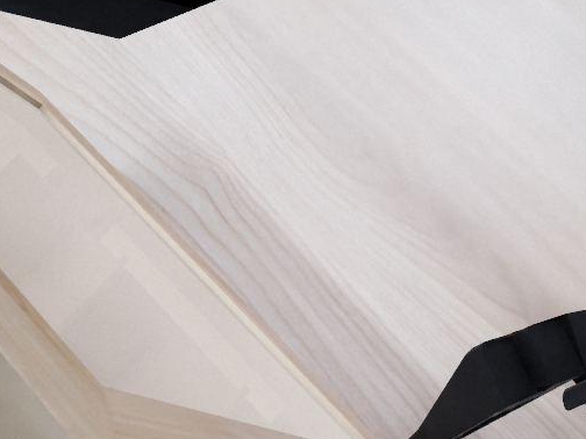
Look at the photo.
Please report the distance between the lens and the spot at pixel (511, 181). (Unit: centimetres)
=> 44.6 centimetres
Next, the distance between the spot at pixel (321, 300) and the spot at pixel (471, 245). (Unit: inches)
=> 2.7 inches
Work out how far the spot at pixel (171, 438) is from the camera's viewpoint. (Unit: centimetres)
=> 16.2 centimetres
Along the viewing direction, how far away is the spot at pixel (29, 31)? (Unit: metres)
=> 0.539 metres
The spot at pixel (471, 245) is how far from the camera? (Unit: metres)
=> 0.442 metres
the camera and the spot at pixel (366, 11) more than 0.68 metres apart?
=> No
